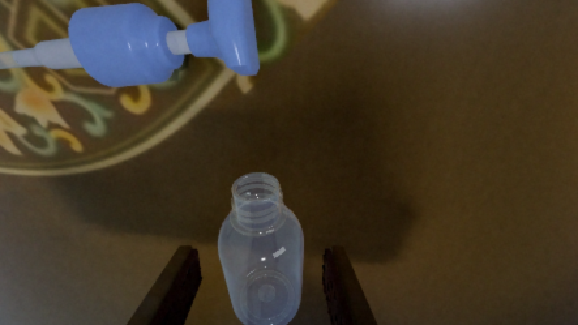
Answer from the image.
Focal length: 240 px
Operator: How far is the blue pump cap at pixel <125, 50> from where the picture was taken, in centimeters?
Robot: 5.8 centimeters.
Operator: Give me the depth of the clear small bottle at pixel <253, 264>. Use centimeters.
Robot: 7.9 centimeters.
Operator: How do the spot at <78, 58> and the spot at <183, 248> compare, which is closer to the camera?
Robot: The spot at <78, 58>.
Operator: The spot at <335, 277> — depth, in centimeters?
Robot: 7.9 centimeters.
Operator: Is the spot at <171, 282> more distant from the camera than 4 centimeters? (Y/N)
Robot: Y.
Operator: 4 centimeters — is the spot at <251, 55> closer than that to the camera? (Y/N)
Robot: N.
Operator: What distance separates the spot at <196, 50> from the camera, in centimeters?
Robot: 6.2 centimeters.
Operator: What distance separates the spot at <346, 269> from the camera, in centimeters?
Robot: 8.2 centimeters.
